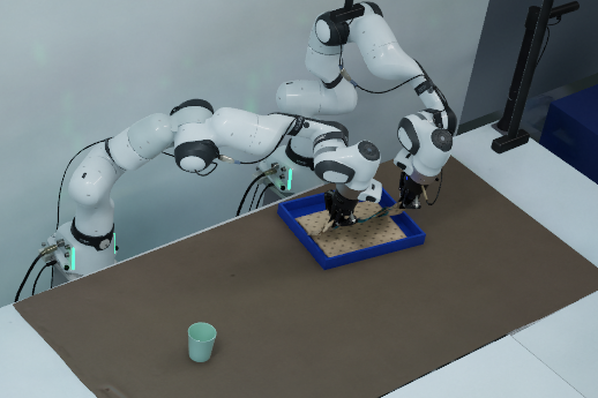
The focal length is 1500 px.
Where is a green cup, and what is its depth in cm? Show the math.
Location: (203, 333)
Opposite edges: (202, 323), (202, 362)
Size in pixels = 362 - 323 = 39 px
True size ~ 10.4 cm
Distance from the camera = focal length * true size / size in pixels = 1500 * 10.4 / 39 = 400.0 cm
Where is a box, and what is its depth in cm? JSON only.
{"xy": [306, 207], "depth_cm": 463.3}
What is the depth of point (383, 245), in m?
4.46
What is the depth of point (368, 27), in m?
4.34
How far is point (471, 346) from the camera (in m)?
4.19
